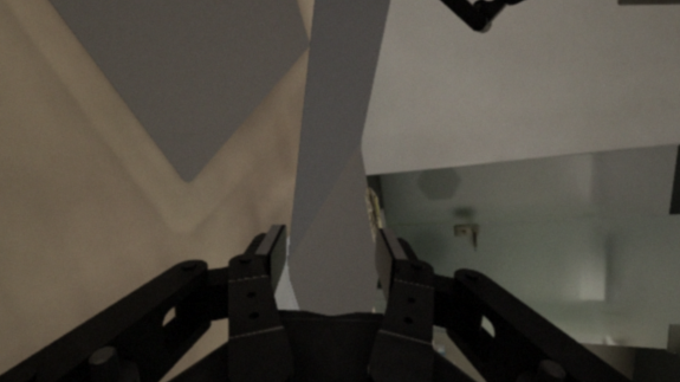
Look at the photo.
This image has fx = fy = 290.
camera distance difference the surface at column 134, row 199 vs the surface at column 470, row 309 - 5.2 centimetres
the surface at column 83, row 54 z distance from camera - 13.6 centimetres
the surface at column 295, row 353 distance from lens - 7.0 centimetres
